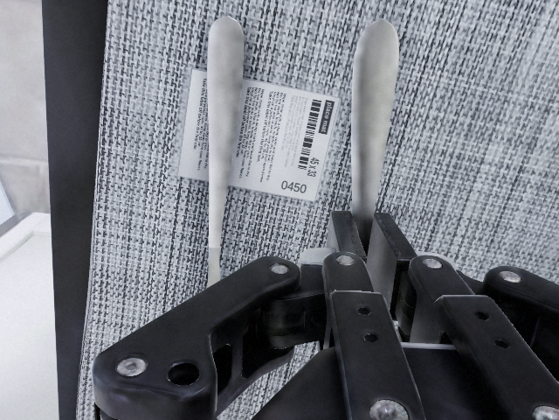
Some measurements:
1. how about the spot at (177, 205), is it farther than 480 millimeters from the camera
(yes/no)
no
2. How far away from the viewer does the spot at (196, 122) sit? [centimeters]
19.2 centimeters
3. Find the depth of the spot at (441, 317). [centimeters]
10.4 centimeters
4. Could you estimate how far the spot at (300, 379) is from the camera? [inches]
3.5 inches
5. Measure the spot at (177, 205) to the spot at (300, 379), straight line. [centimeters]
13.2 centimeters
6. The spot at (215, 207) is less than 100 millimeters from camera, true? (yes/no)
no
